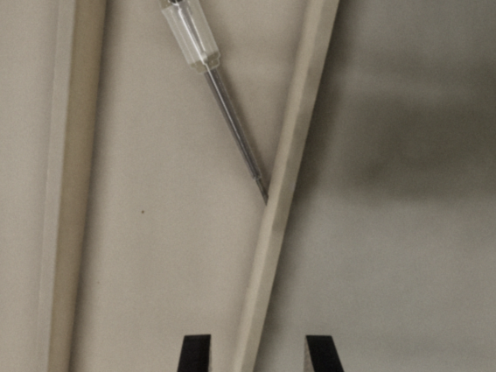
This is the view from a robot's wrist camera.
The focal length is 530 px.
In the camera picture, the jaws need to travel toward the surface at column 110, row 125 by going up.
The remaining forward travel before the fingers are even with the surface at column 110, row 125 is 10 cm.
The lateral correction needed for the surface at column 110, row 125 is to the left.
The horizontal and vertical correction to target the surface at column 58, row 192 is 7 cm to the left and 3 cm up.
From the lens, the surface at column 58, row 192 is about 21 cm away.
